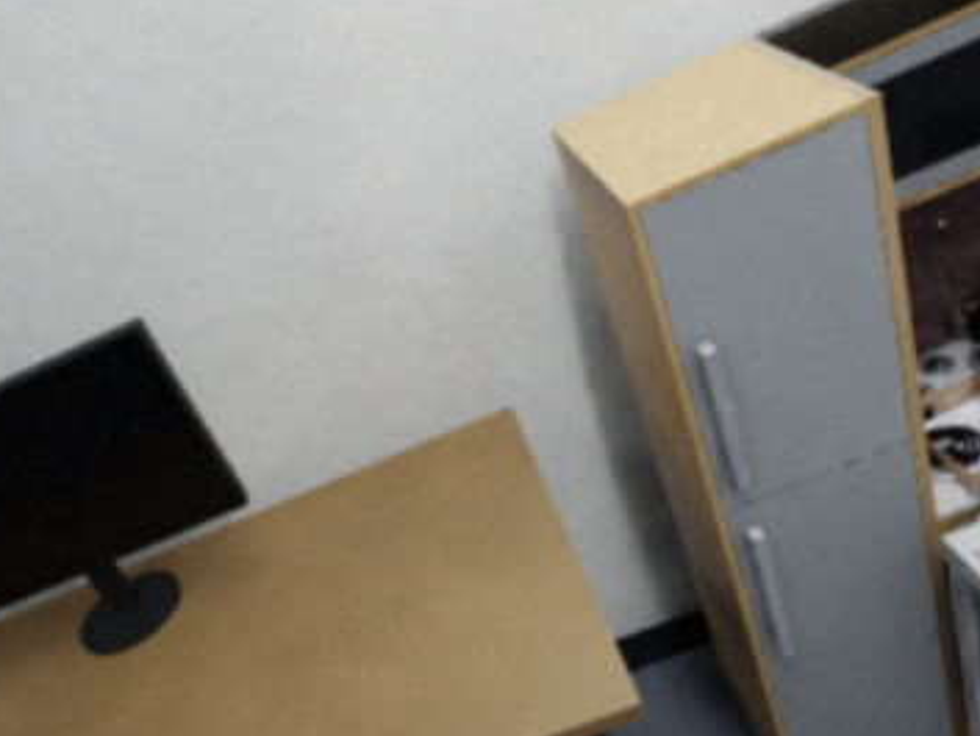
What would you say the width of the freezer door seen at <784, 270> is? 27 cm
